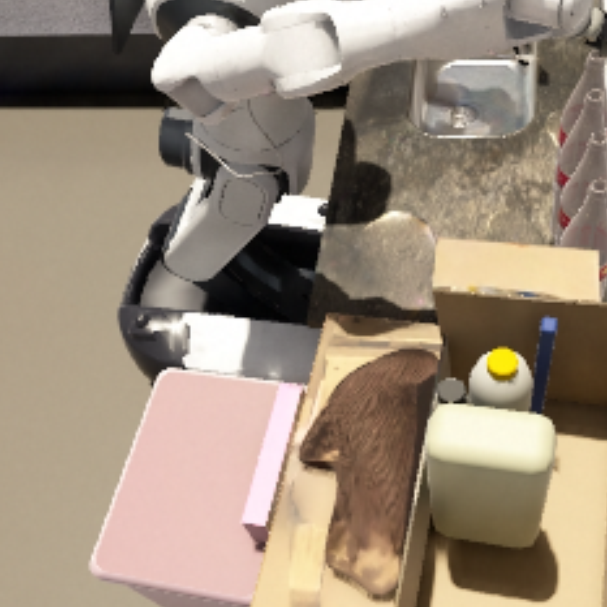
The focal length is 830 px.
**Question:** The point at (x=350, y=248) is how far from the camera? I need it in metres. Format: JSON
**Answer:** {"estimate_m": 1.58}

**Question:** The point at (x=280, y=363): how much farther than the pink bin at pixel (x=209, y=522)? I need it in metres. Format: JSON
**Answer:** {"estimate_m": 0.74}

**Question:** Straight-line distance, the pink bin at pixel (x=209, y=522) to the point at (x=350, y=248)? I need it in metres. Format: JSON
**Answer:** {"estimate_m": 0.57}

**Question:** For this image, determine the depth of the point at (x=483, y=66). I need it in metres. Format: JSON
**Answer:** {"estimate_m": 2.01}

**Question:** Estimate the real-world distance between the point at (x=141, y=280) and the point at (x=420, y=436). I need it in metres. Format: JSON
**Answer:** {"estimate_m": 1.36}

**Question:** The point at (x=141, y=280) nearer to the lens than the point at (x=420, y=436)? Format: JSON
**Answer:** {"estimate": false}

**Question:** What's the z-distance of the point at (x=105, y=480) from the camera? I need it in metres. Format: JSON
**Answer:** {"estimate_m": 2.38}

